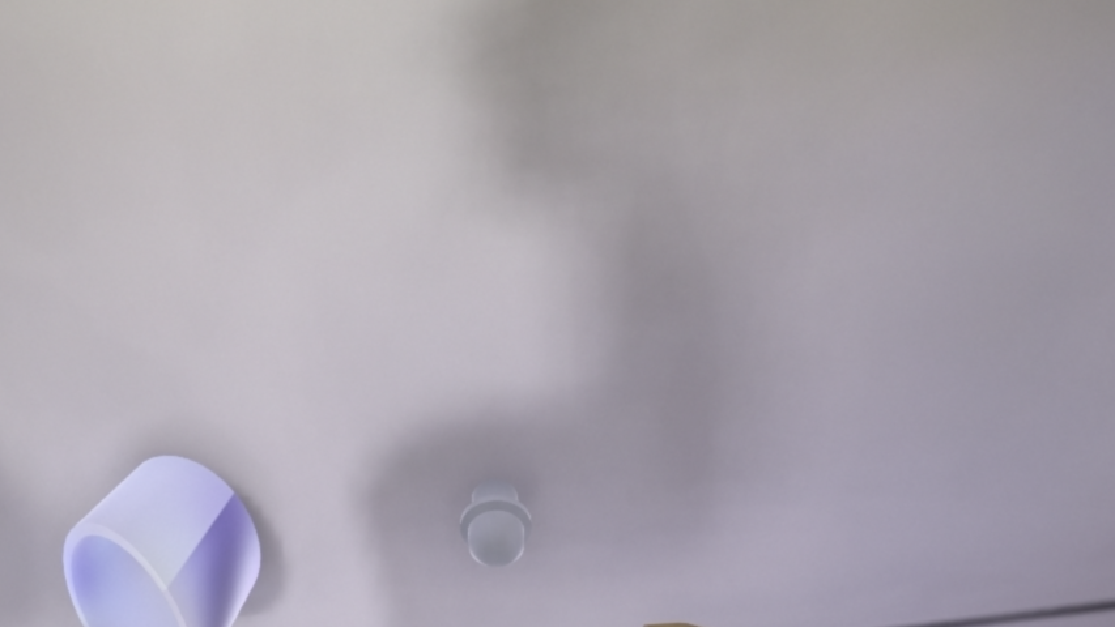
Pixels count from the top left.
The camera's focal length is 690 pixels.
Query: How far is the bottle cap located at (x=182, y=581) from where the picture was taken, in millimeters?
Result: 95 millimeters
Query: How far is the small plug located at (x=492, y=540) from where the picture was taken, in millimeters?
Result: 100 millimeters
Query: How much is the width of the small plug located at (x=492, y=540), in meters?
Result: 0.011 meters
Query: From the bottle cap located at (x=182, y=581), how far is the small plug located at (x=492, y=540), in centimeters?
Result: 4.3 centimeters
